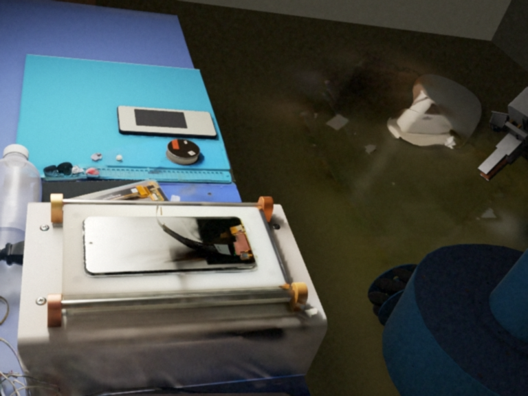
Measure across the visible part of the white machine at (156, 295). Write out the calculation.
Real size ≈ 27.4 cm
Opposite edges: (20, 294), (318, 298)
Size in the image = √((318 − 20)² + (298 − 294)²) = 298 px
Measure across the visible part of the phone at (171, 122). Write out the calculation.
Real size ≈ 15.1 cm
Opposite edges: (117, 120), (214, 125)
Size in the image = √((214 − 117)² + (125 − 120)²) = 97 px
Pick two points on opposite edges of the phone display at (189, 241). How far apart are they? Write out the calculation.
Real size ≈ 15.7 cm
Opposite edges: (85, 245), (248, 239)
Size in the image = √((248 − 85)² + (245 − 239)²) = 163 px
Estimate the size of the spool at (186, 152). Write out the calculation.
Real size ≈ 5.1 cm
Opposite edges: (165, 152), (200, 152)
Size in the image = 200 − 165 = 35 px
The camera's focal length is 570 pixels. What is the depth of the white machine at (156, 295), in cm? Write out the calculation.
Depth = focal length × real size / size in the image = 570 × 27.4 / 298 = 52.4 cm
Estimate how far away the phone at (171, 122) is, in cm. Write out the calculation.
Depth = focal length × real size / size in the image = 570 × 15.1 / 97 = 88.7 cm
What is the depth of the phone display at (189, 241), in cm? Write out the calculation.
Depth = focal length × real size / size in the image = 570 × 15.7 / 163 = 54.9 cm
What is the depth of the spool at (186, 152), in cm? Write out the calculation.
Depth = focal length × real size / size in the image = 570 × 5.1 / 35 = 83.1 cm
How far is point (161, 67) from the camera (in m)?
1.04
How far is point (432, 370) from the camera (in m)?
1.28
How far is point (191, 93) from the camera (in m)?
0.99
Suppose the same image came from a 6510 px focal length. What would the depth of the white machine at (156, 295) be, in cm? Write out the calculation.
Depth = focal length × real size / size in the image = 6510 × 27.4 / 298 = 598.6 cm
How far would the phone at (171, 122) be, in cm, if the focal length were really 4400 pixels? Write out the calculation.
Depth = focal length × real size / size in the image = 4400 × 15.1 / 97 = 684.9 cm
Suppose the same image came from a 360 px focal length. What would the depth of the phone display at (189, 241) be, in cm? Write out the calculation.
Depth = focal length × real size / size in the image = 360 × 15.7 / 163 = 34.7 cm
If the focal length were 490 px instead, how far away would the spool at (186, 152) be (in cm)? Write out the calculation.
Depth = focal length × real size / size in the image = 490 × 5.1 / 35 = 71.4 cm
